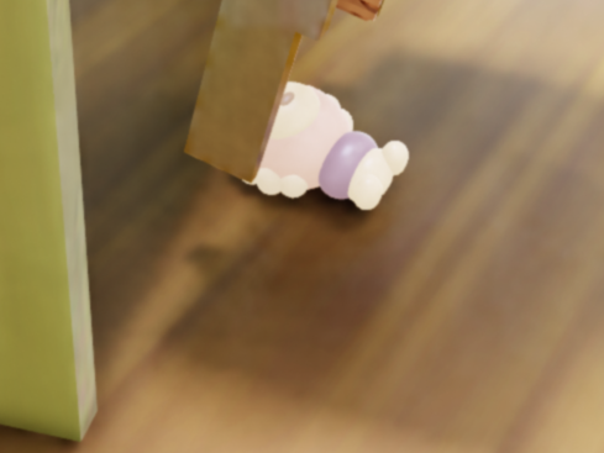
**Question:** How far apart, point to point, are the surface at (x=390, y=30) and the surface at (x=483, y=145)?
[1] 3.5 cm
[2] 6.1 cm
**Answer:** 2

**Question:** Where along the depth axis is the surface at (x=282, y=270), counting from the camera?
[1] 31.7 cm
[2] 19.1 cm
[3] 11.5 cm
[4] 52.5 cm
**Answer:** 1

**Question:** Pick the farther one: the surface at (x=237, y=106) or the surface at (x=483, y=145).
[1] the surface at (x=237, y=106)
[2] the surface at (x=483, y=145)
**Answer:** 2

